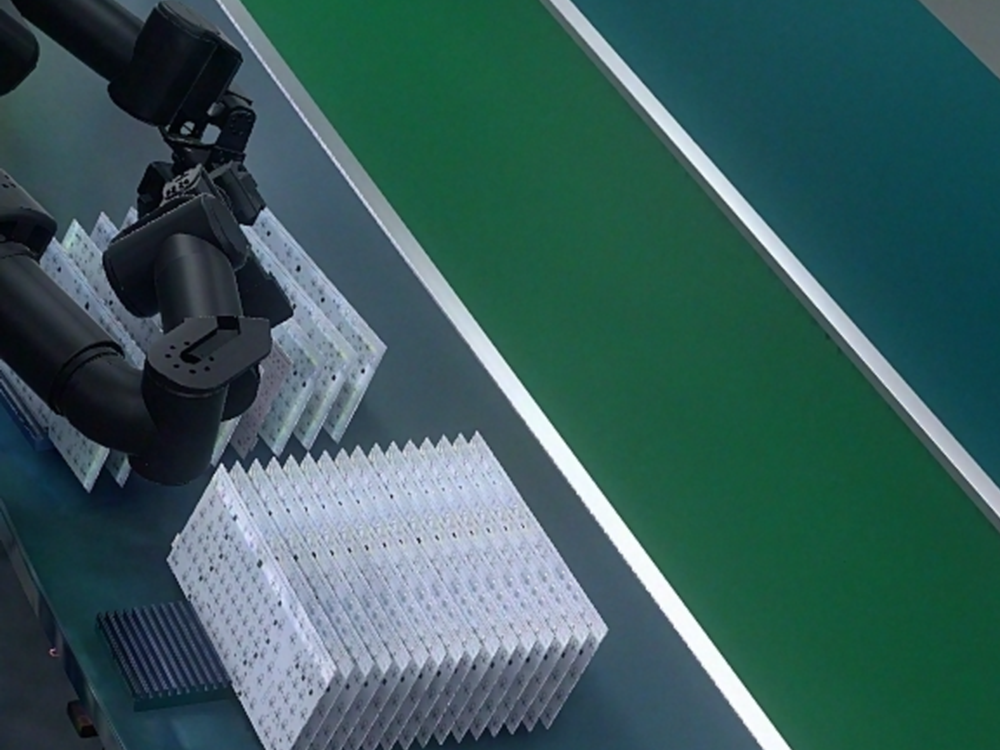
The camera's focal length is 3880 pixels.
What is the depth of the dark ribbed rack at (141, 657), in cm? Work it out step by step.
Real size ≈ 10.7 cm
Edge pixels: (110, 663), (215, 648)
Size in pixels = √((215 − 110)² + (663 − 648)²) = 106 px
Depth = focal length × real size / size in pixels = 3880 × 10.7 / 106 = 391.7 cm
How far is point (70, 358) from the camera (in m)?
3.45
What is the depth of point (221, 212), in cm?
365.2
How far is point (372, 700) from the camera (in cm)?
381.5
